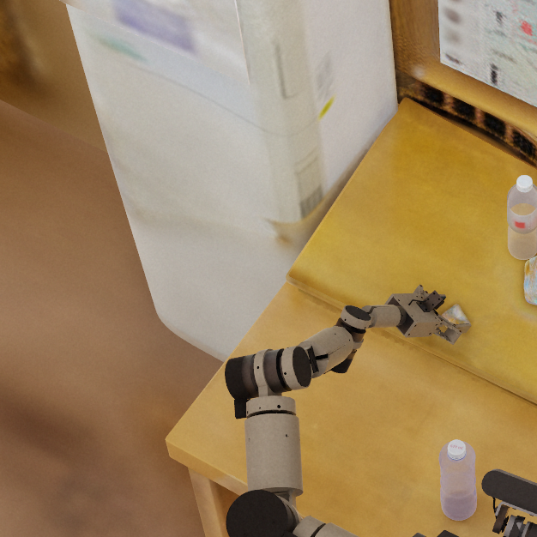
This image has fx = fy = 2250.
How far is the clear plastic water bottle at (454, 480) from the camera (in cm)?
430.7
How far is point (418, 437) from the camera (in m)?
4.419
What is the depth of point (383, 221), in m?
4.607
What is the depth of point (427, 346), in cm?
445.8
